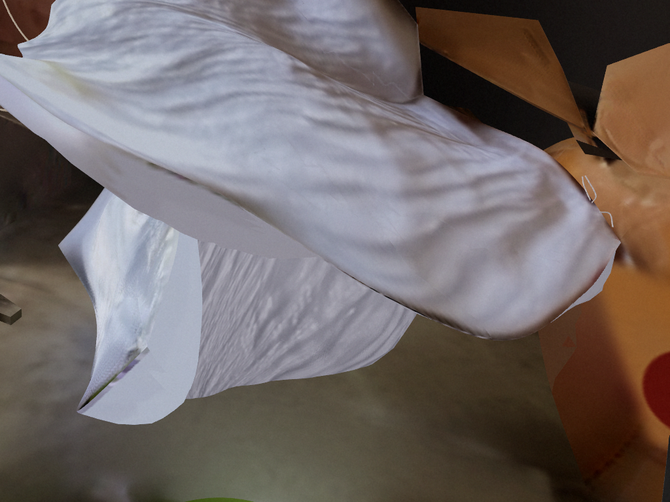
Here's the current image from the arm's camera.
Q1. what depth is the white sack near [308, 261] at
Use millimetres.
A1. 399 mm.

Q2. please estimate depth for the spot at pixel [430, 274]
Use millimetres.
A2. 297 mm.

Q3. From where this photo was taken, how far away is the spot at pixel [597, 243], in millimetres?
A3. 309 mm.

